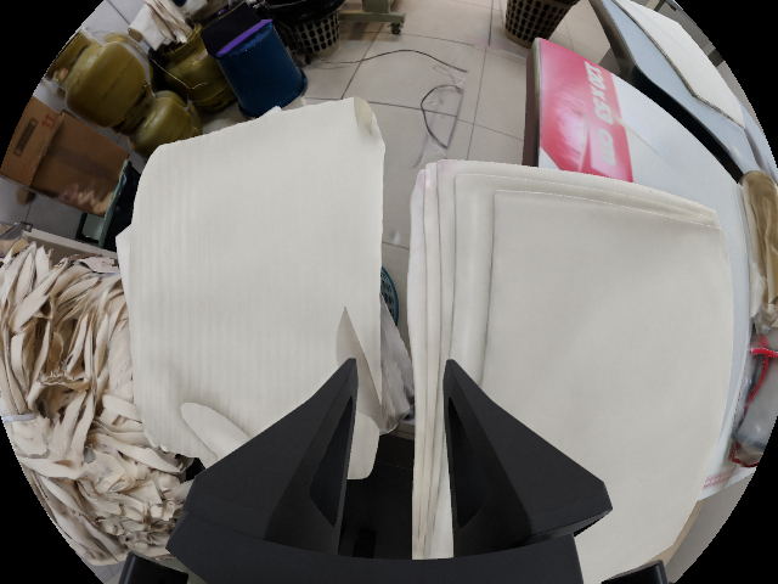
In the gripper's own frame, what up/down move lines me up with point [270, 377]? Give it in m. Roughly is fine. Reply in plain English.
In the gripper frame, the vertical correction needed to align with point [270, 377] is 0.14 metres down.
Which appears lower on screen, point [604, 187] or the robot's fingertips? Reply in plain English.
In the frame, the robot's fingertips appear lower than point [604, 187].
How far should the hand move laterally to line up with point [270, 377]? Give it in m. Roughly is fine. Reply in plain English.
The sideways correction needed to align the end effector with point [270, 377] is 0.14 metres left.
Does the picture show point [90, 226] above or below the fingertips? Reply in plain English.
Point [90, 226] appears above the fingertips in the picture.
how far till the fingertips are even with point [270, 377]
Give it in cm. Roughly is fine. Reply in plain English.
Along the tool axis, point [270, 377] sits beyond the tool tip by 12 centimetres.
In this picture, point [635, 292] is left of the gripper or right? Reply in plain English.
Horizontally, point [635, 292] is offset from the gripper to the right.
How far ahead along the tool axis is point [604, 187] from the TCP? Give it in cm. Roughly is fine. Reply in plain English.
Counting only the direction the gripper points, point [604, 187] is ahead of the jaw tips by 12 centimetres.
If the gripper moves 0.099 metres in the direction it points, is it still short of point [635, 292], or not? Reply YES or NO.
NO.
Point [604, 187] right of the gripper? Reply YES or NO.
YES.
